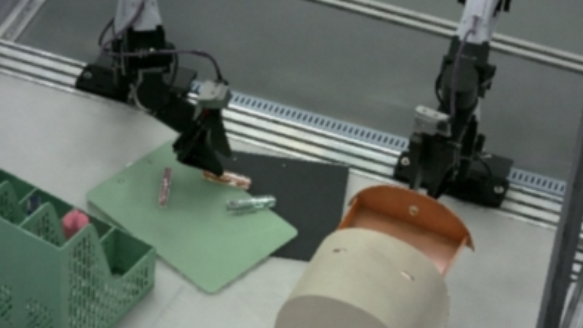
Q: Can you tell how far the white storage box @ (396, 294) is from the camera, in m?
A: Around 3.32 m.
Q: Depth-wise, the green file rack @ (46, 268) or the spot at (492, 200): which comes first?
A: The green file rack @ (46, 268).
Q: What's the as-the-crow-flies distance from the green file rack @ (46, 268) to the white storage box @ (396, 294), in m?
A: Around 0.53 m.
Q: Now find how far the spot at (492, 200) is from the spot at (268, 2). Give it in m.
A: Around 0.70 m.
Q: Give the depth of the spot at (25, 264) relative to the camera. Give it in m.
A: Around 3.35 m.
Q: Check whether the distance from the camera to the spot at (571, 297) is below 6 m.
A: Yes.
